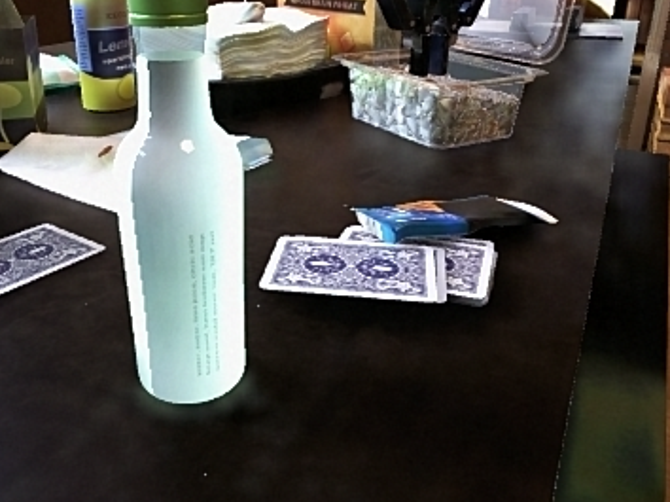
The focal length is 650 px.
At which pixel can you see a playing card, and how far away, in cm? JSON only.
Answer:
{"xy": [301, 260], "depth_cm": 35.6}

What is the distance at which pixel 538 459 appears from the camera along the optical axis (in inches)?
9.85

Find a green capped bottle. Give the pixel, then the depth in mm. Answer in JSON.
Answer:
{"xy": [192, 184], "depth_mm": 224}

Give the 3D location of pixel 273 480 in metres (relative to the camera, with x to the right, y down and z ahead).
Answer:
(-0.022, 0.080, 0.235)

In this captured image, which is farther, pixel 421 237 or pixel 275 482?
pixel 421 237

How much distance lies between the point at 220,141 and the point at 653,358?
0.759 m

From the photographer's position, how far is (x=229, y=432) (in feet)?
0.836

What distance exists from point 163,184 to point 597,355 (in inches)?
29.16

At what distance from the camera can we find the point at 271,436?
0.254 meters

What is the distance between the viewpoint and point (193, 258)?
237 millimetres

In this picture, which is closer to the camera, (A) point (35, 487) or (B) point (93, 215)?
(A) point (35, 487)

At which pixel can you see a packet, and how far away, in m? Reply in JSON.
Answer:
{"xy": [434, 220], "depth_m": 0.395}

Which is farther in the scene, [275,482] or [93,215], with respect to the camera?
[93,215]

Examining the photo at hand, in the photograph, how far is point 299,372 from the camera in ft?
0.955

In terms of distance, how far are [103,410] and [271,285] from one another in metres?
0.103

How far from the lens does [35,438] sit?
0.247 metres

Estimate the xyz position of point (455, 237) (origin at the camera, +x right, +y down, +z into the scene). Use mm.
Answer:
(73, -9, 409)

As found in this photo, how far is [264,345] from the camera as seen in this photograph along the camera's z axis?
1.011ft

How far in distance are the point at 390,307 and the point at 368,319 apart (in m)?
0.017

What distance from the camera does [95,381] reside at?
27.9 cm
